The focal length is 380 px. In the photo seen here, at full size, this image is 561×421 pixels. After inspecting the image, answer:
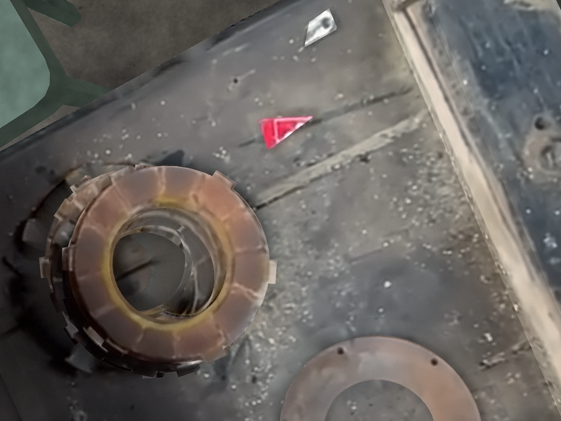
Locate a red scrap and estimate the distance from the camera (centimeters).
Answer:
(279, 130), 20.4 centimeters

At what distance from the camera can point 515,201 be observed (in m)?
0.187

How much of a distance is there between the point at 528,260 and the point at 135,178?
19.9 centimetres

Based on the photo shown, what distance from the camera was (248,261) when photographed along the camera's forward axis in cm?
18.4

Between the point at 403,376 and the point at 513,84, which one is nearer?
the point at 513,84

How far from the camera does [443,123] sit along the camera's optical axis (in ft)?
0.630

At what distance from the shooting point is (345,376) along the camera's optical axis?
205 mm

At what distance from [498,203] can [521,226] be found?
0.016m

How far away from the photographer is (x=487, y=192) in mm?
191

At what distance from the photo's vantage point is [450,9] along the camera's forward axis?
185 mm

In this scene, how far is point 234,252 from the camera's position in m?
0.184

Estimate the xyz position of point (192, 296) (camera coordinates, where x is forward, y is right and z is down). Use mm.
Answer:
(197, -45, 45)

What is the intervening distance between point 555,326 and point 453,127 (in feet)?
0.368

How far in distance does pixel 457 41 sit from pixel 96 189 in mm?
196

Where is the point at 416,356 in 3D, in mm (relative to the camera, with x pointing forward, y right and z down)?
(203, 73, 78)

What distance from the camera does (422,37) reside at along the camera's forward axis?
0.191 meters

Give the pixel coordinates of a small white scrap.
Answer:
(322, 27)

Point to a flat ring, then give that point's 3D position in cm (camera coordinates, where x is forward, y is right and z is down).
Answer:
[452,393], at (20.3, 9.1, 9.7)
